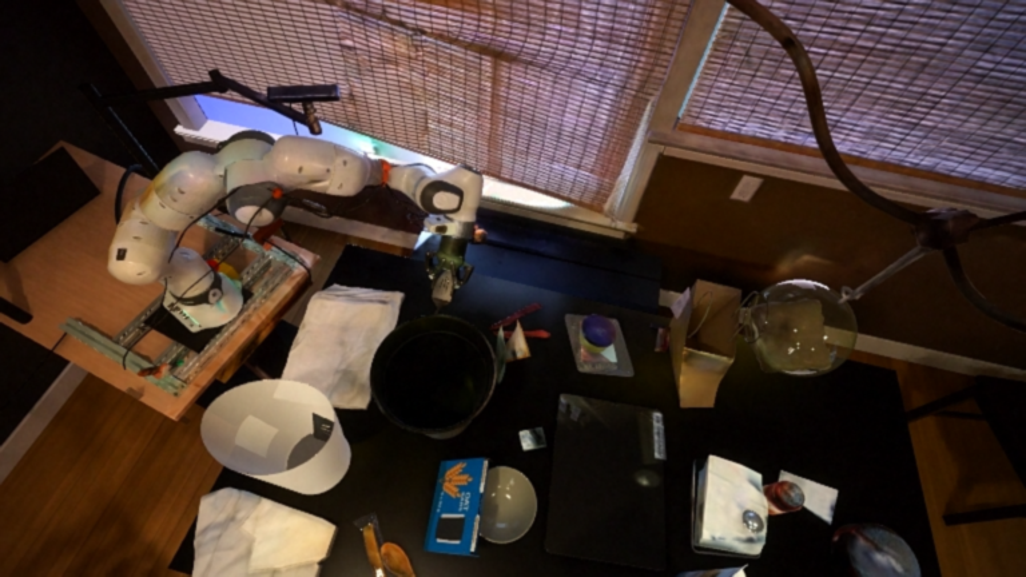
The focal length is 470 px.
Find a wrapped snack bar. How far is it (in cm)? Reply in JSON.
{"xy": [380, 562], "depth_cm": 105.0}
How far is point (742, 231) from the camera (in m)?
1.852
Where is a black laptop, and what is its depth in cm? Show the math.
Position in the image: (589, 512)
Opposite edges: (604, 562), (620, 403)
Size in the image = √((620 - 604)² + (562 - 403)²) = 160 px
Real size ≈ 38.1 cm
Depth = focal length × real size / size in the image = 470 × 38.1 / 160 = 111.9 cm
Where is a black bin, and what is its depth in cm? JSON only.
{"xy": [438, 373], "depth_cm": 128.5}
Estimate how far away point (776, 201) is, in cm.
169.0
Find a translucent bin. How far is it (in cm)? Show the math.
Position in the image: (249, 441)
Opposite edges: (208, 406), (351, 454)
Size in the image = √((351 - 208)² + (454 - 406)²) = 151 px
Real size ≈ 33.9 cm
Depth = focal length × real size / size in the image = 470 × 33.9 / 151 = 105.5 cm
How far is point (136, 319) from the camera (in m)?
1.331
